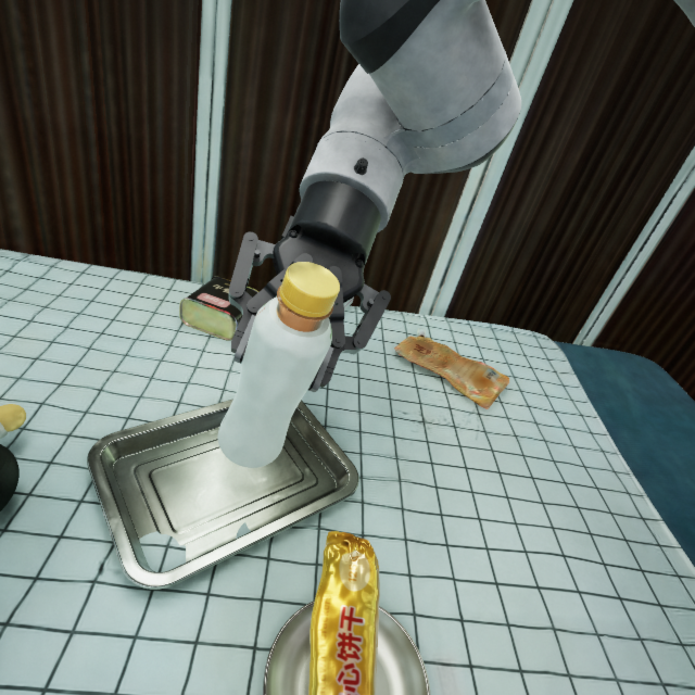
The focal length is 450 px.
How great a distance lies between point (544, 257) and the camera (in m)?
0.91

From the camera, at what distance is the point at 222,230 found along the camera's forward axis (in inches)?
35.29

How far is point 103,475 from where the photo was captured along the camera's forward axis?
43.2 cm

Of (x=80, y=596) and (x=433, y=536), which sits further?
(x=433, y=536)

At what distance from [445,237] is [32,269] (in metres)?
0.69

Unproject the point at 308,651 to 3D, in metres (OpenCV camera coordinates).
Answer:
(-0.031, 0.247, 0.368)

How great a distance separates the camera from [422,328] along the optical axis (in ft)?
2.65

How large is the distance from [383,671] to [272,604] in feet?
0.35

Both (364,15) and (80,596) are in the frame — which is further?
(80,596)

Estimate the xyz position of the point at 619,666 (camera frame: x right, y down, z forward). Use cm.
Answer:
(24.9, 29.2, 41.4)

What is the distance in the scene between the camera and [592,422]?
28.11 inches

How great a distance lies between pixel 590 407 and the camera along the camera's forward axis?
0.75 metres

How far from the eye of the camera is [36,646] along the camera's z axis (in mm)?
330

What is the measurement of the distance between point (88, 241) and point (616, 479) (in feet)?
3.06

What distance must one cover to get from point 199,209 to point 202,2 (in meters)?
0.32

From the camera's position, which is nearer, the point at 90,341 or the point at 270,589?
the point at 270,589

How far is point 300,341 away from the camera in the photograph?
31.9 centimetres

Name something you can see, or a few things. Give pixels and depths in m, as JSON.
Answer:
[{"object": "white bottle", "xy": [262, 433], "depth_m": 0.392}, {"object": "tray", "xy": [189, 500], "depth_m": 0.451}, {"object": "gold snack packet", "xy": [342, 641], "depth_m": 0.327}, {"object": "brown pouch", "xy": [483, 380], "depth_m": 0.722}]
